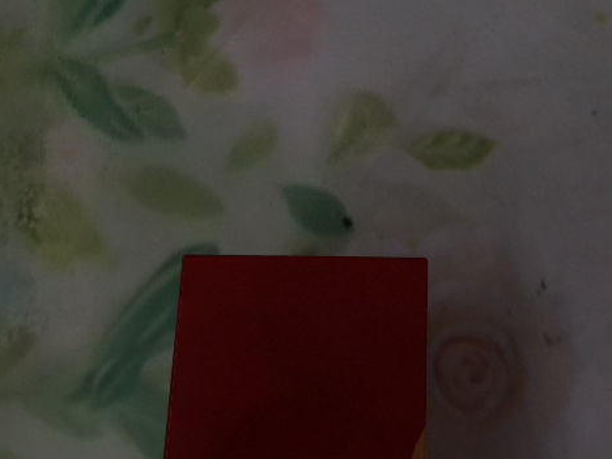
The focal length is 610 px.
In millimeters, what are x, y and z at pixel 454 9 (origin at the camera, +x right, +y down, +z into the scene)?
(56, -83, 229)

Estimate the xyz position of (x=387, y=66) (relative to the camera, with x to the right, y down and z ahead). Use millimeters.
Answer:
(30, -61, 225)

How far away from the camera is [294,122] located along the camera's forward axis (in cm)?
22.2

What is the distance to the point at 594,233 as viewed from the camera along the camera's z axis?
20.8 centimetres

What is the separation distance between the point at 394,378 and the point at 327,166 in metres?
0.125

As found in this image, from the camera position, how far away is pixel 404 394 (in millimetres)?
102

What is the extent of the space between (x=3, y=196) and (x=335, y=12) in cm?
13.7

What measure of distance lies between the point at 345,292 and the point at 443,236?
11.2 centimetres

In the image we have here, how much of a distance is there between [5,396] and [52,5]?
0.142 metres

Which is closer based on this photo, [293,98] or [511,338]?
[511,338]

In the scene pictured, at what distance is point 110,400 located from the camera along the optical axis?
20.5 cm

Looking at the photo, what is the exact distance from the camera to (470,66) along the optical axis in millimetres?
224

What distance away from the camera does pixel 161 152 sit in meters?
0.222

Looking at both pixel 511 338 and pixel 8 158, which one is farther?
pixel 8 158

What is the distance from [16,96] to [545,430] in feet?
0.720

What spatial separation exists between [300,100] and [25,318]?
0.121 meters

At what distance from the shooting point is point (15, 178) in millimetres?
223

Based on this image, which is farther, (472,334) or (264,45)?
(264,45)

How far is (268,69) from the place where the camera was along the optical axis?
8.94 inches

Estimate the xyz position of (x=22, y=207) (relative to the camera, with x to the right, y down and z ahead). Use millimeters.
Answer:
(-98, -8, 221)

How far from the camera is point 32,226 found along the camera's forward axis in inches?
8.62
